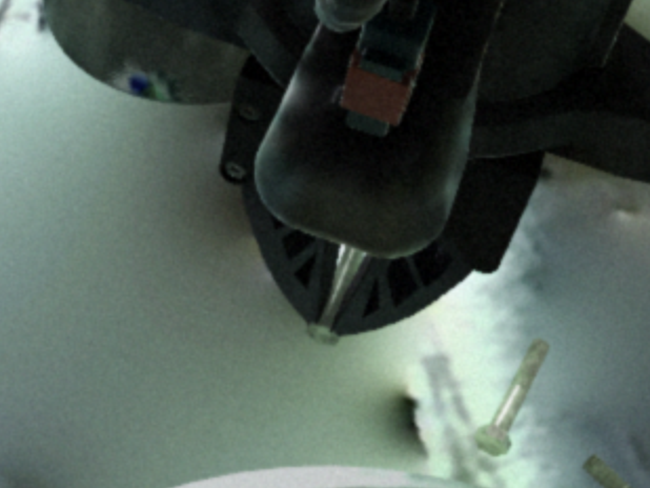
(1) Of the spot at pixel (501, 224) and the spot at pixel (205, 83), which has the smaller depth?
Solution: The spot at pixel (501, 224)
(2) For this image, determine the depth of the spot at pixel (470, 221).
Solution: 12.2 inches
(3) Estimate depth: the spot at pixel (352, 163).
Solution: 8.9 inches
